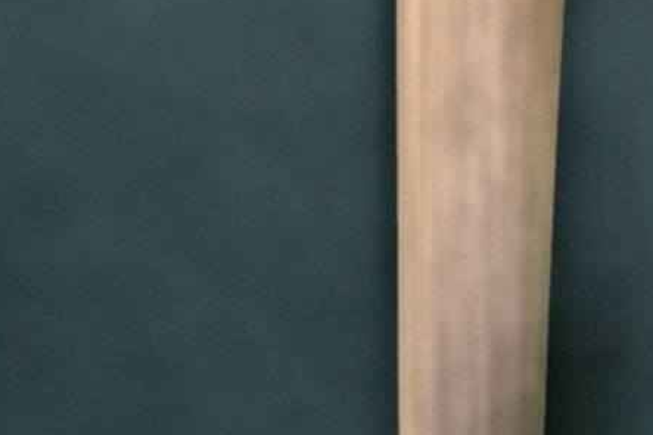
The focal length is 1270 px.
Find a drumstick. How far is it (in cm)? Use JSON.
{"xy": [478, 75], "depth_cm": 10.8}
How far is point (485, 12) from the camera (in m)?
0.106
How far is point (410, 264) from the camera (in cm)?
12.0
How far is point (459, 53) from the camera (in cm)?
10.8
